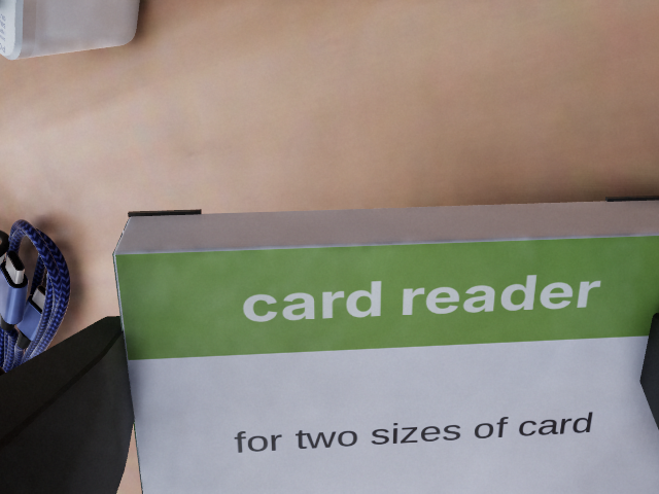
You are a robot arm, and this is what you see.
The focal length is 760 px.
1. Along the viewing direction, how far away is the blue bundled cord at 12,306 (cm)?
Depth: 25.0cm.
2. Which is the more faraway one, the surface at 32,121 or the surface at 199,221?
Probably the surface at 32,121.
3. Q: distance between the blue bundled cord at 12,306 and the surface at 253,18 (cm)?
My estimate is 14.3cm.
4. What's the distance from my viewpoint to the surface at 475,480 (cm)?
About 11.5cm from the camera.
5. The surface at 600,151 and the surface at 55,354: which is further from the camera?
The surface at 600,151 is more distant.
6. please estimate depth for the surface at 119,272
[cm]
Approximately 9.7cm.
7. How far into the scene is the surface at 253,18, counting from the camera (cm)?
Its depth is about 15.9cm.
